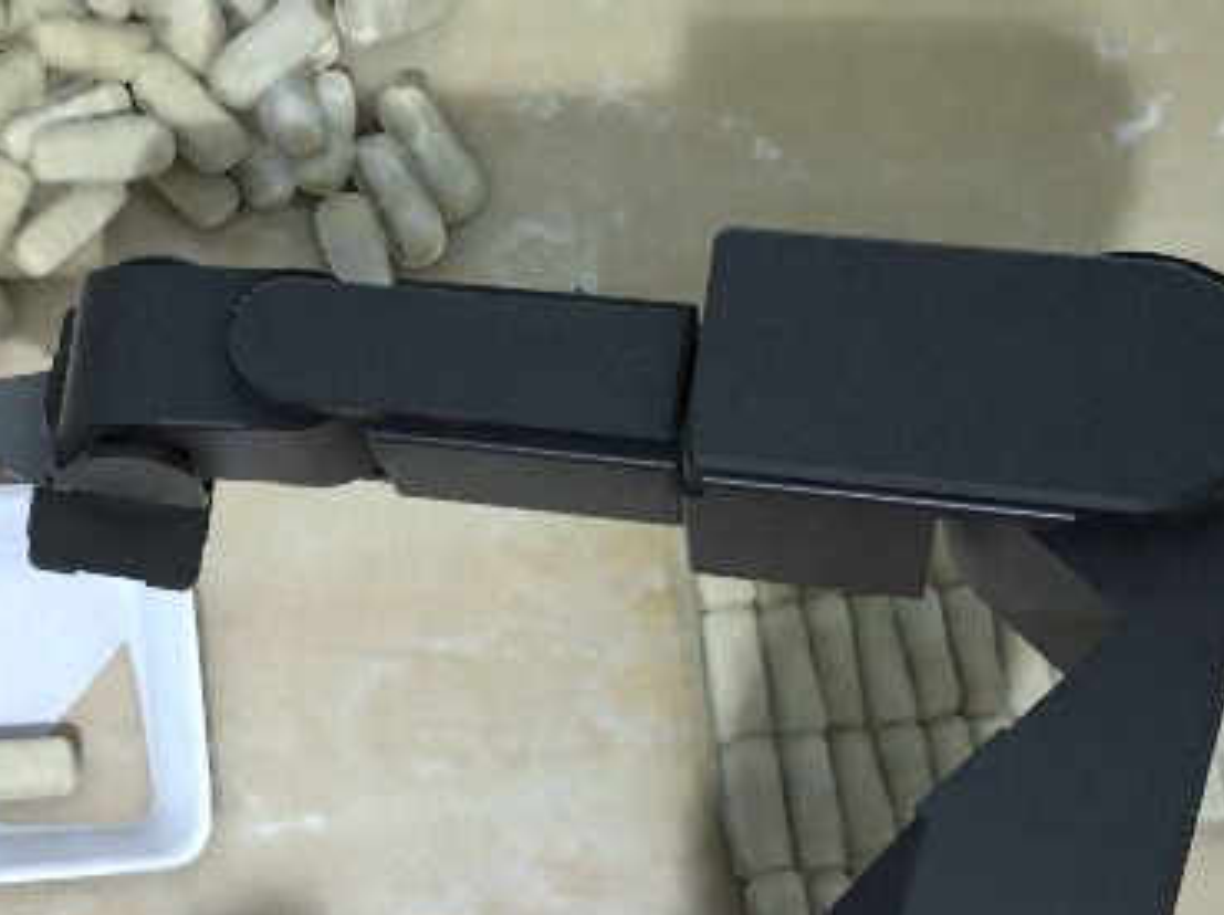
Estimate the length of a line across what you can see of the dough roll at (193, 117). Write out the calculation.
Physical size ≈ 6.0 cm
Edge pixels: (142, 66), (238, 162)
Apparent size = √((238 − 142)² + (162 − 66)²) = 136 px
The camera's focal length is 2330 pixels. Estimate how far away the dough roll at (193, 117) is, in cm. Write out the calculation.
Distance from the camera = focal length × physical size ÷ apparent size = 2330 × 6.0 ÷ 136 = 102.8 cm
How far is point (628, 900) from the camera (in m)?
1.051
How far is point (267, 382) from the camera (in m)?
0.754
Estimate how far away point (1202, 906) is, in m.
1.098
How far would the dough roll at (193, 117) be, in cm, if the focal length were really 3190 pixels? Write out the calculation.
Distance from the camera = focal length × physical size ÷ apparent size = 3190 × 6.0 ÷ 136 = 140.7 cm
